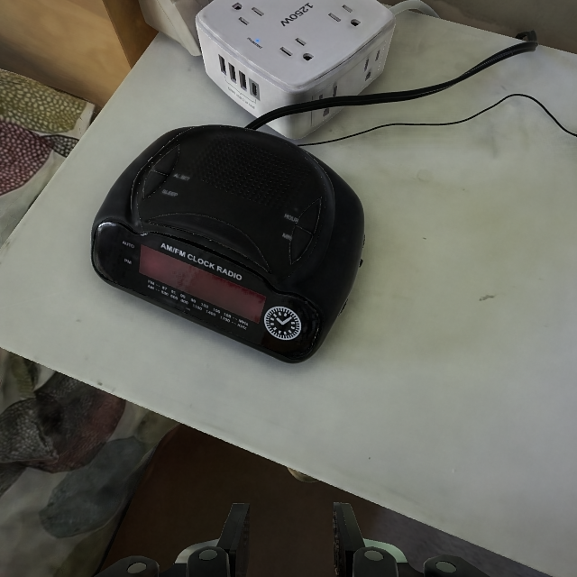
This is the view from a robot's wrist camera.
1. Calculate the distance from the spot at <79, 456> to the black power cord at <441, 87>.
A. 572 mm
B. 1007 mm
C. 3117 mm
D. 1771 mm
A. 572 mm
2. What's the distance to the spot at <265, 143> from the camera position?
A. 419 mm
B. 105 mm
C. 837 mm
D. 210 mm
D. 210 mm
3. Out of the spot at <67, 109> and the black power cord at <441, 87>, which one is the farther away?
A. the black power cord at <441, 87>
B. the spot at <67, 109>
B. the spot at <67, 109>
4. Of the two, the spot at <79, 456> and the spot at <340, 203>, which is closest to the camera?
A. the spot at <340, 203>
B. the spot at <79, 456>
A. the spot at <340, 203>
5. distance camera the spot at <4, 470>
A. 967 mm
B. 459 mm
B. 459 mm
